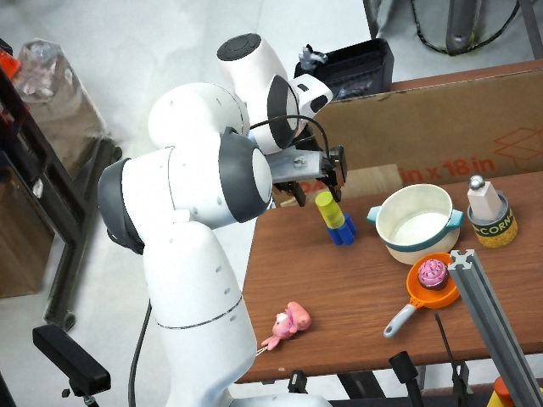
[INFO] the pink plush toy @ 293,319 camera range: 2.89 metres.
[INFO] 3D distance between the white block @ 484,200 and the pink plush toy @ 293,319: 0.35 metres.
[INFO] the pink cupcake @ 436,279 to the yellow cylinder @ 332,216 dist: 0.22 metres.
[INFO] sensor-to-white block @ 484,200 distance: 2.81 metres.
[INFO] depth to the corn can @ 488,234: 2.85 metres.
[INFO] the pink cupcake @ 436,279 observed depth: 2.82 metres.
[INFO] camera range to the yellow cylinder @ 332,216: 2.95 metres.
